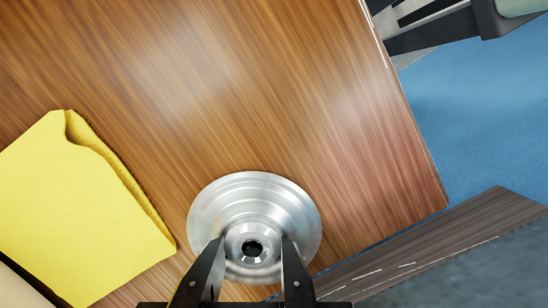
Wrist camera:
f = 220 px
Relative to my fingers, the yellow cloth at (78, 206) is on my left.
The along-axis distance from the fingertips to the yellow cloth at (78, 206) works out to 0.007 metres.
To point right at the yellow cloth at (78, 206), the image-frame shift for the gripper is up.
